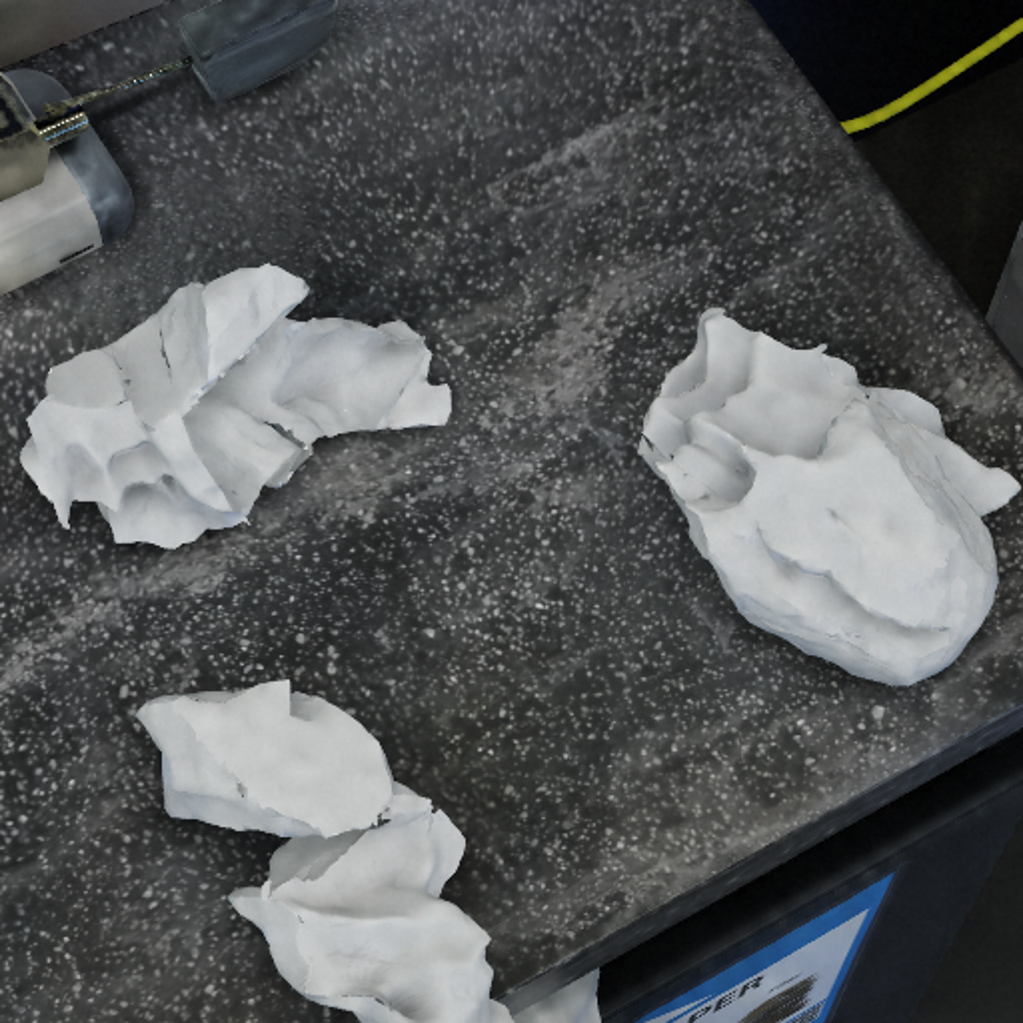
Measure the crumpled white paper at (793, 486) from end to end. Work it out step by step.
Actual size ≈ 14.6 cm
Edges: (649, 407), (992, 597)
Size in pixels = sqrt((992 - 649)^2 + (597 - 407)^2) = 392 px
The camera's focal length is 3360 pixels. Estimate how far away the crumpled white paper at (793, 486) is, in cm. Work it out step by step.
Distance from the camera = focal length * actual size / size in pixels = 3360 * 14.6 / 392 = 125.1 cm
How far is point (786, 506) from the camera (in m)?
1.23
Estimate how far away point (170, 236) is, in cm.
135.0
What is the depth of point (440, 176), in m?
1.37
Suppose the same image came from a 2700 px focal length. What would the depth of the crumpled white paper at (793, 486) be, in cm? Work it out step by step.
Distance from the camera = focal length * actual size / size in pixels = 2700 * 14.6 / 392 = 100.6 cm
